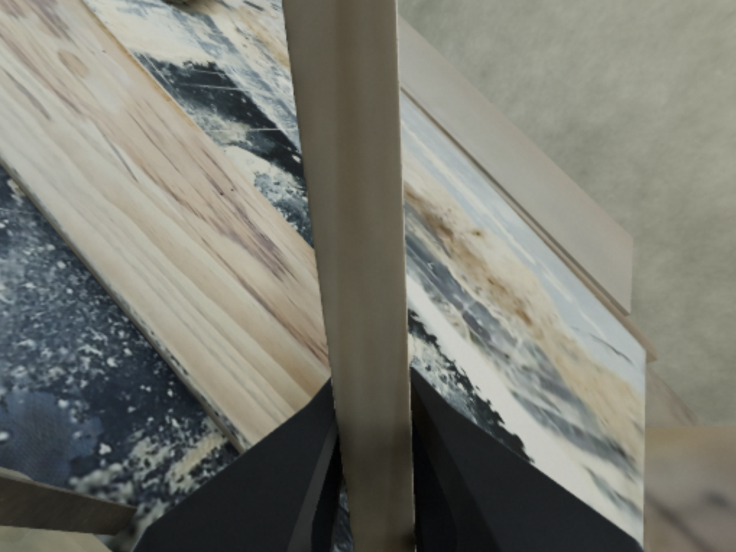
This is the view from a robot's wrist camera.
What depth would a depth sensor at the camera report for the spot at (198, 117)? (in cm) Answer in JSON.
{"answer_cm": 43.8}
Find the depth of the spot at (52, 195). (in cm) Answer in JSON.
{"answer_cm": 26.4}
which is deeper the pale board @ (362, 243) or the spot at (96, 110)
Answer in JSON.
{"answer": "spot at (96, 110)"}
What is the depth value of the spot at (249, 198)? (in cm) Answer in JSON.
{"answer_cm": 37.2}
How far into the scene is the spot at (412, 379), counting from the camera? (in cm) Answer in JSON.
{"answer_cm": 9.6}
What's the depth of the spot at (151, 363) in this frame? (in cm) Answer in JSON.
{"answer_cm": 24.3}
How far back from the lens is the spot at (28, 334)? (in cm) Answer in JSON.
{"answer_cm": 21.7}
